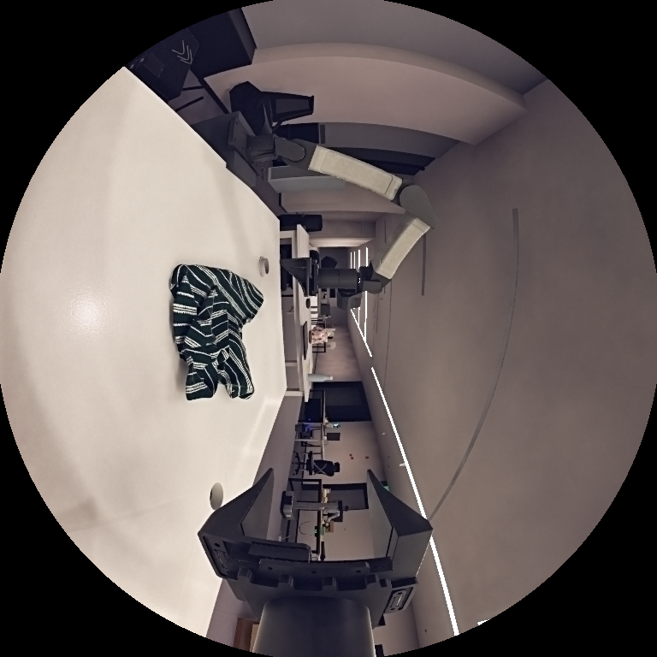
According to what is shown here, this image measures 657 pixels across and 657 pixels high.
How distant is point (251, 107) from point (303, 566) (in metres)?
1.915

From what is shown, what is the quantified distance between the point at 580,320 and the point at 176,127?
6.781 ft

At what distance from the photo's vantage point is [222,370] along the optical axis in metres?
0.318

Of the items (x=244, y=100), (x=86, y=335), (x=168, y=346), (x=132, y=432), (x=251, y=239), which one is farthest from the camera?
(x=244, y=100)

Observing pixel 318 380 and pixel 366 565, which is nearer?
pixel 366 565

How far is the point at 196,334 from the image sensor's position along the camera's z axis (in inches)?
9.65

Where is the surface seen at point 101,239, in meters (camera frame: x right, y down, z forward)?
(-0.191, -0.074, 0.114)

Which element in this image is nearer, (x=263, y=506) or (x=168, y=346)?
(x=263, y=506)

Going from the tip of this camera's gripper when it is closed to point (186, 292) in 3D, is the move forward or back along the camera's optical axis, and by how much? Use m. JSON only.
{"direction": "forward", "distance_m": 0.084}

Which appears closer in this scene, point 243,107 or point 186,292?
point 186,292

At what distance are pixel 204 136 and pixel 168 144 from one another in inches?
8.81

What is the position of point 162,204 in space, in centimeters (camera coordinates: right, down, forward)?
(-19.1, -14.3, 18.9)

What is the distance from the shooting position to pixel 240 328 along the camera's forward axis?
446 millimetres

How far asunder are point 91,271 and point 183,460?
0.796 feet

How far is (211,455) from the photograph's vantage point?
11.58 inches

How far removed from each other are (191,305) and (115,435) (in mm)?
179

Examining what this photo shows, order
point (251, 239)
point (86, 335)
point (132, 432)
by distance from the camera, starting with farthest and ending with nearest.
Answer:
point (251, 239) > point (132, 432) > point (86, 335)

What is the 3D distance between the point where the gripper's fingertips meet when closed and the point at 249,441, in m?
0.388

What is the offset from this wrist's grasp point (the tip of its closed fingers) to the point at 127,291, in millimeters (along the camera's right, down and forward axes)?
(-183, -153, 0)

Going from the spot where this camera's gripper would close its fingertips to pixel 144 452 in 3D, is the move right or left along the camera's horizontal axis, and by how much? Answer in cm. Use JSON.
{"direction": "left", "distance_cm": 18.1}

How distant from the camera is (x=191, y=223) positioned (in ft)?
0.840

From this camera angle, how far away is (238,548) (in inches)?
2.90

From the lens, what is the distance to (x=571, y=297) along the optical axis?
957mm

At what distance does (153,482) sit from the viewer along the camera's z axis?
155 mm

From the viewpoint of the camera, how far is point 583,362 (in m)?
0.850

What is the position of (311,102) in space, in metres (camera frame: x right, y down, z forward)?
(-0.121, -1.647, 1.086)

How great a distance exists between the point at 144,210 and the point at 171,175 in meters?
0.070
